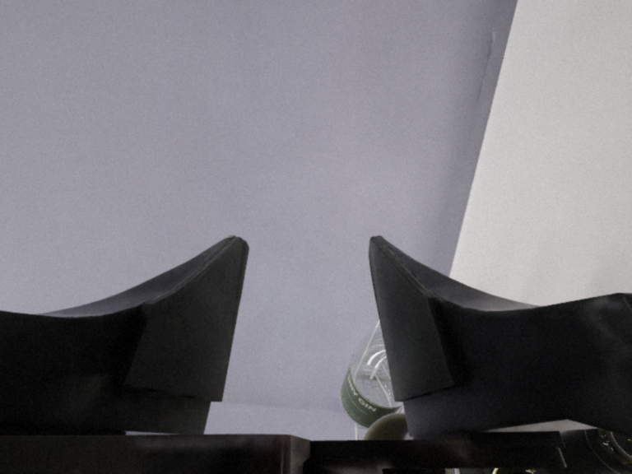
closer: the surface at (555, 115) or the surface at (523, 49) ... the surface at (555, 115)
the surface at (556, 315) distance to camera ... 38 millimeters
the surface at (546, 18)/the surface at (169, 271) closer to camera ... the surface at (169, 271)
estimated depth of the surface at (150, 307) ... 68 millimeters
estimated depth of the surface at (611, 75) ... 263 millimeters
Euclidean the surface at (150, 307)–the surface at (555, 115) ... 412 millimeters
